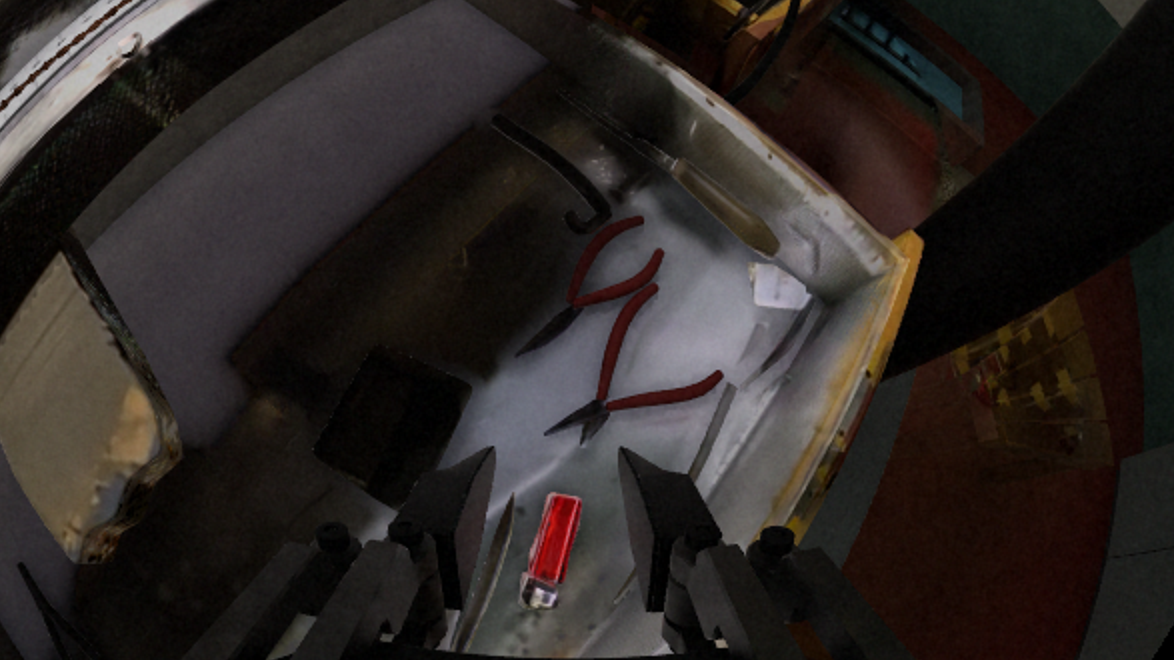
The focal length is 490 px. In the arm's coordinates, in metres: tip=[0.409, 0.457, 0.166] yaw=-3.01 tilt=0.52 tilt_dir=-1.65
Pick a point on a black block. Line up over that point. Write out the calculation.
Black block: pixel (409, 435)
Going straight down, the gripper lands at: (529, 473)
Gap right in the picture ≈ -0.070 m
Gap up in the picture ≈ 0.017 m
Picture right, in the arm's axes = (cos(yaw), sin(yaw)) = (cos(-3.01), sin(-3.01)) = (-0.991, -0.131)
Picture up, in the arm's axes = (-sin(yaw), cos(yaw)) = (0.131, -0.991)
Move = gap right × picture right + gap up × picture up = -0.070 × (-0.991, -0.131) + 0.017 × (0.131, -0.991) = (0.072, -0.008) m
New position = tip + move = (0.409, 0.457) + (0.072, -0.008) = (0.481, 0.449) m
Distance to move = √(0.072² + (-0.008)²) = 0.072 m
Lined up already (within 0.02 m)? 0.072 ≥ 0.02, so no
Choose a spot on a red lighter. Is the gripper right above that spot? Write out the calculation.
Red lighter: pixel (551, 537)
Going straight down, the gripper lands at: (529, 473)
Gap right in the picture ≈ 0.013 m
Gap up in the picture ≈ -0.039 m
Picture right, in the arm's axes = (cos(yaw), sin(yaw)) = (cos(-3.01), sin(-3.01)) = (-0.991, -0.131)
Picture up, in the arm's axes = (-sin(yaw), cos(yaw)) = (0.131, -0.991)
Move = gap right × picture right + gap up × picture up = 0.013 × (-0.991, -0.131) + (-0.039) × (0.131, -0.991) = (-0.018, 0.037) m
New position = tip + move = (0.409, 0.457) + (-0.018, 0.037) = (0.391, 0.494) m
Distance to move = √((-0.018)² + 0.037²) = 0.041 m
Lined up (within 0.02 m)? 0.041 ≥ 0.02, so no
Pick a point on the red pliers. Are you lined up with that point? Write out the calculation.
Red pliers: pixel (595, 417)
Going straight down, the gripper lands at: (529, 473)
Gap right in the picture ≈ 0.040 m
Gap up in the picture ≈ 0.035 m
Picture right, in the arm's axes = (cos(yaw), sin(yaw)) = (cos(-3.01), sin(-3.01)) = (-0.991, -0.131)
Picture up, in the arm's axes = (-sin(yaw), cos(yaw)) = (0.131, -0.991)
Move = gap right × picture right + gap up × picture up = 0.040 × (-0.991, -0.131) + 0.035 × (0.131, -0.991) = (-0.035, -0.040) m
New position = tip + move = (0.409, 0.457) + (-0.035, -0.040) = (0.374, 0.417) m
Distance to move = √((-0.035)² + (-0.040)²) = 0.053 m
Lined up (within 0.02 m)? 0.053 ≥ 0.02, so no
